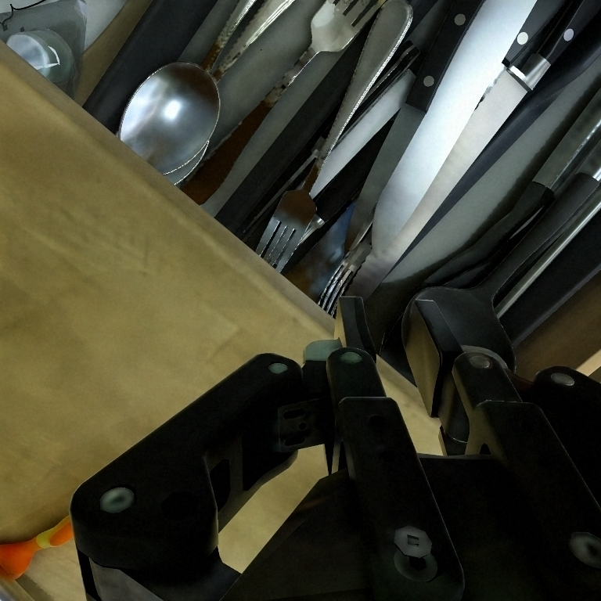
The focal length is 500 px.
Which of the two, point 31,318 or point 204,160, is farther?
point 204,160

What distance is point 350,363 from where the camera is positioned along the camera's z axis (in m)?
0.12

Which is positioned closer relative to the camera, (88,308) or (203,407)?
(203,407)

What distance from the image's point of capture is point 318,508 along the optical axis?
84mm

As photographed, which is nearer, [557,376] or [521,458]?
[521,458]

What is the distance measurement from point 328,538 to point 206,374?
0.15m

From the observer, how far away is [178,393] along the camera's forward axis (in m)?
0.22

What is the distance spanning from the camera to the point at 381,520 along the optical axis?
0.07 meters

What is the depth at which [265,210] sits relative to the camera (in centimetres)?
36.7

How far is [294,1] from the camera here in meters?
0.32

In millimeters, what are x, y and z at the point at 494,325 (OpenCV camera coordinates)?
(145, 19, 370)

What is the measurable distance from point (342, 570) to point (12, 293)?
0.19m

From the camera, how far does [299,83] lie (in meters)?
0.34

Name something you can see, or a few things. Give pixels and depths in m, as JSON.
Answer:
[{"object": "dinner fork", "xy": [295, 213], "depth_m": 0.362}, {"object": "black handled utensil", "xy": [401, 60], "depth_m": 0.325}, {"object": "kitchen knife", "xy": [421, 93], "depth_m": 0.326}, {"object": "metal spoon", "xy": [175, 89], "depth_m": 0.333}]

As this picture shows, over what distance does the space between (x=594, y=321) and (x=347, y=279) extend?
0.18 m

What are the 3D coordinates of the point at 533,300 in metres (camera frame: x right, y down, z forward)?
(0.181, 0.000, 0.386)

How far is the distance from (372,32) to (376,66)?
21 millimetres

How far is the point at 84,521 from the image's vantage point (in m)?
0.08
